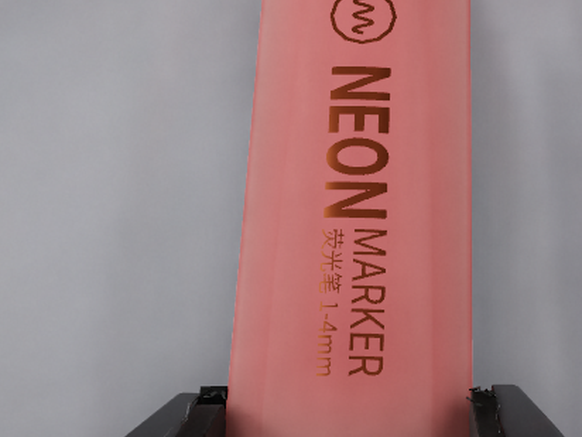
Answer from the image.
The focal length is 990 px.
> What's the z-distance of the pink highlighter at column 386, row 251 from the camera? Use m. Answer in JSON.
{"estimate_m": 0.096}
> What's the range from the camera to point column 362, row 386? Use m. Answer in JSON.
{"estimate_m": 0.091}
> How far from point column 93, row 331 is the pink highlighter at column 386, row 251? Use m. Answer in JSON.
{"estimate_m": 0.055}
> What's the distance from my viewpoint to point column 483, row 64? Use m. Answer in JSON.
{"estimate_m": 0.145}
